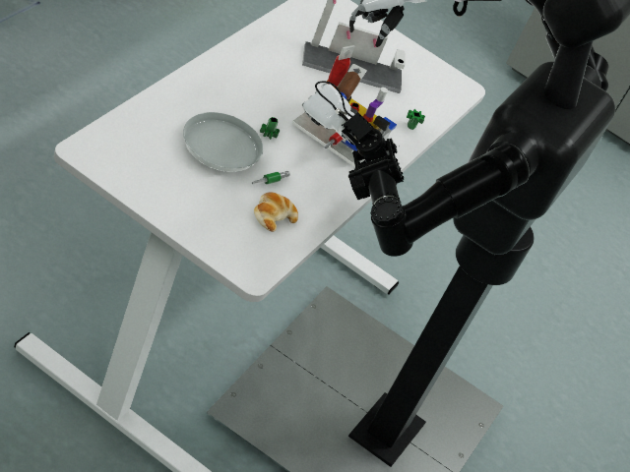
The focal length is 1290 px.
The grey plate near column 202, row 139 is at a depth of 295cm.
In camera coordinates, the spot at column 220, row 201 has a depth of 284cm.
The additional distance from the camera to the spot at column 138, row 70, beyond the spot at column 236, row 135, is 128cm.
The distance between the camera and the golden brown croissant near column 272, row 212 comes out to 282cm.
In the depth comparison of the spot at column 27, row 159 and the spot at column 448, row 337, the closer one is the spot at column 448, row 337.
